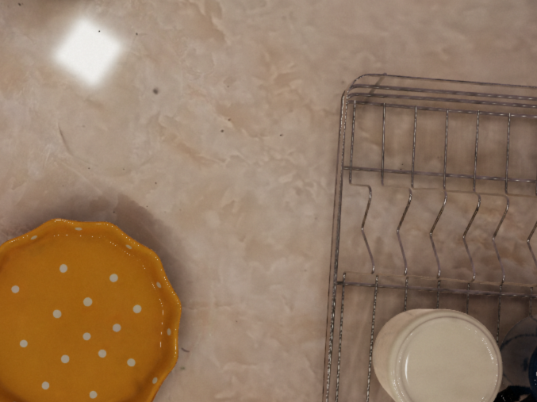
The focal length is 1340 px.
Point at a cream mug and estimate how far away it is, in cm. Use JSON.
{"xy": [424, 346], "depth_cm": 116.6}
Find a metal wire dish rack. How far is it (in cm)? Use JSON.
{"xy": [342, 123], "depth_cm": 118.1}
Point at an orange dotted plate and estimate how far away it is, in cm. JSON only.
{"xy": [105, 329], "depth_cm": 123.6}
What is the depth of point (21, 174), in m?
1.267
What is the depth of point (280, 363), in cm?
127.1
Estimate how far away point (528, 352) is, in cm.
118.5
